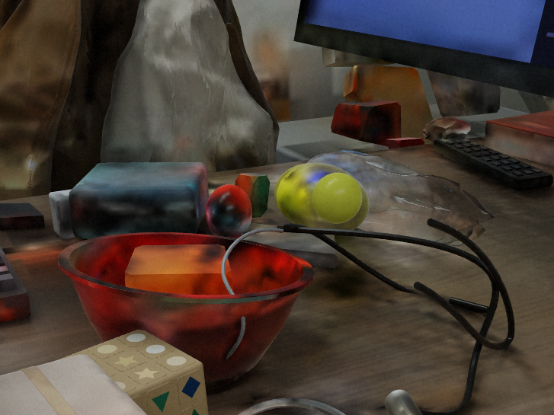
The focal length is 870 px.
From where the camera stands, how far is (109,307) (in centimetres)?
46.0

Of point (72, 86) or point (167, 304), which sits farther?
point (72, 86)

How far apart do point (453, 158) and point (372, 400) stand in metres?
0.567

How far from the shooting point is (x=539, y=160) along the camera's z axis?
99.2 cm

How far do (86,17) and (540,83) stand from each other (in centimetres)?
60.9

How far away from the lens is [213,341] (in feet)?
1.524

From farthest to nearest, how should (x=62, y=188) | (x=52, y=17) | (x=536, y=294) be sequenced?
(x=62, y=188)
(x=52, y=17)
(x=536, y=294)

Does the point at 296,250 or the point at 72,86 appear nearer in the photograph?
the point at 296,250

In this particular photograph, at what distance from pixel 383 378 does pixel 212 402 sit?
105 mm

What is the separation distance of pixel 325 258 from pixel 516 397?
0.229m

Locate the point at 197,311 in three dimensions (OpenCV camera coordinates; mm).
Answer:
(-41, 54, 449)

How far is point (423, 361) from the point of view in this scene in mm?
540

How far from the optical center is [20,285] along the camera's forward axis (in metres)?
0.619

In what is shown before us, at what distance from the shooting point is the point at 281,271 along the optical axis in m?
0.555

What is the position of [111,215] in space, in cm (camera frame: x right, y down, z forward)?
(-14.4, 0.7, 75.4)

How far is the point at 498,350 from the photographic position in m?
0.552

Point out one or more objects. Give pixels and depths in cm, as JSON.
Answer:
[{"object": "red bowl", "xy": [164, 287], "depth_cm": 50.7}, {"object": "black box", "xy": [8, 212], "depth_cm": 80.7}, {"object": "yellow rounded toy", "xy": [319, 195], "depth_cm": 71.0}, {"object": "black button keypad", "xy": [472, 157], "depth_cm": 97.4}]

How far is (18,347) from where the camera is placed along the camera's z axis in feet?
1.860
